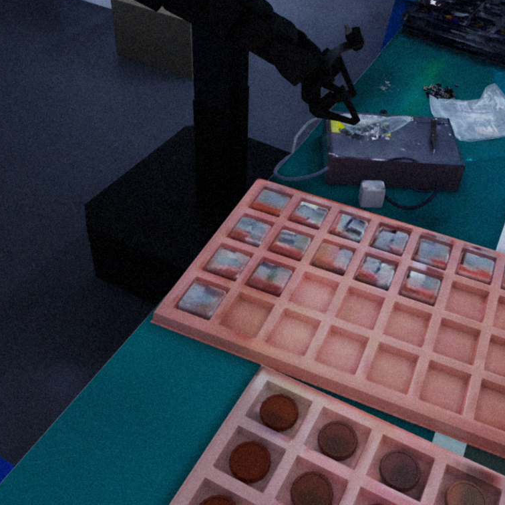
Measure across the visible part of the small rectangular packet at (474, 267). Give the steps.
True span ≈ 5.0 cm
Opposite edges: (459, 262), (492, 273)
Span in pixels = √((492 - 459)² + (273 - 262)²) = 35 px
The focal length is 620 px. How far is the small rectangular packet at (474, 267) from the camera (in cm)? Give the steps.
Depth = focal length · true span / span in pixels = 620 · 5.0 / 35 = 88.6 cm
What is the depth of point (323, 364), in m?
0.776
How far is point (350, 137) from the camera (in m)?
1.098
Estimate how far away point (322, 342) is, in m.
0.802
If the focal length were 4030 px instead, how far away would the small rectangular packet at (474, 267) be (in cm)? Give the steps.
Depth = focal length · true span / span in pixels = 4030 · 5.0 / 35 = 575.7 cm
